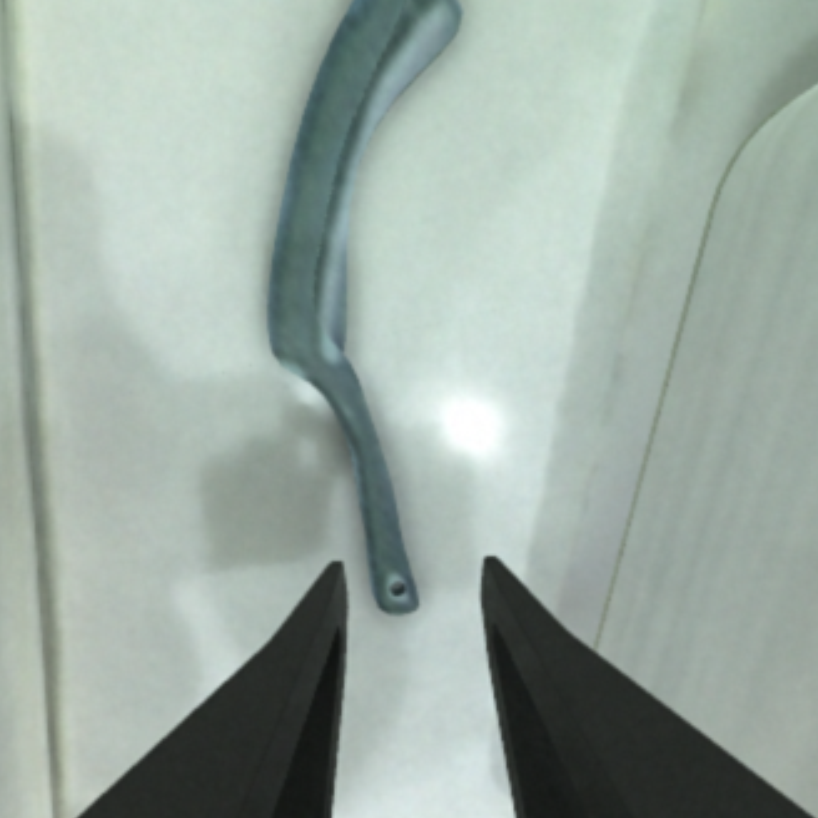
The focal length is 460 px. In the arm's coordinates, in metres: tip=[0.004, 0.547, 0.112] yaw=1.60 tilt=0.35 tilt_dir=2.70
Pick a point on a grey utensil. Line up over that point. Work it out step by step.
Grey utensil: pixel (387, 66)
Going straight down, the gripper lands at: (376, 484)
Gap right in the image ≈ 0.010 m
Gap up in the image ≈ 0.141 m
Image right, in the arm's axes = (cos(yaw), sin(yaw)) = (cos(1.60), sin(1.60)) = (-0.029, 1.000)
Image up, in the arm's axes = (-sin(yaw), cos(yaw)) = (-1.000, -0.029)
Move = gap right × image right + gap up × image up = 0.010 × (-0.029, 1.000) + 0.141 × (-1.000, -0.029) = (-0.141, 0.006) m
Goal = tip + move = (0.004, 0.547) + (-0.141, 0.006) = (-0.137, 0.553) m
Length of the move = √((-0.141)² + 0.006²) = 0.141 m
Lined up before the move (within 0.02 m)? 0.141 ≥ 0.02, so no
